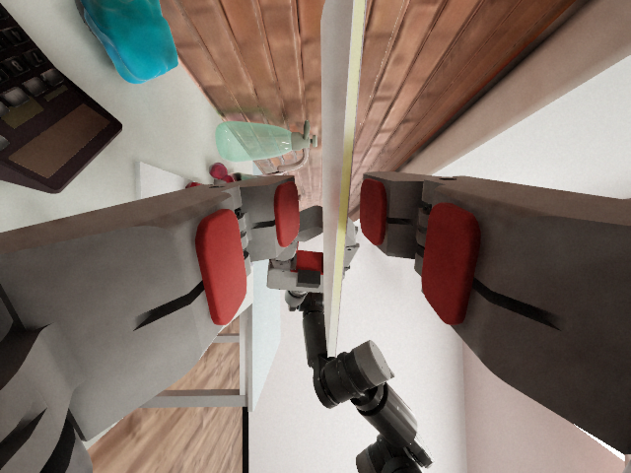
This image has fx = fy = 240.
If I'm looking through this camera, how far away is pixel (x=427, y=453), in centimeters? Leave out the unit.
50.8
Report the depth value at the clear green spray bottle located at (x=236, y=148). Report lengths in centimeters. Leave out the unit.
64.7
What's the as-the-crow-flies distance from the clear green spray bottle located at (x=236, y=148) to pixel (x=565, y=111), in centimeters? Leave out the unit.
71.4
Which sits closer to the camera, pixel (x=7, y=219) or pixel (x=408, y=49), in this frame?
pixel (x=7, y=219)
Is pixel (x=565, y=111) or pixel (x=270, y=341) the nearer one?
pixel (x=565, y=111)
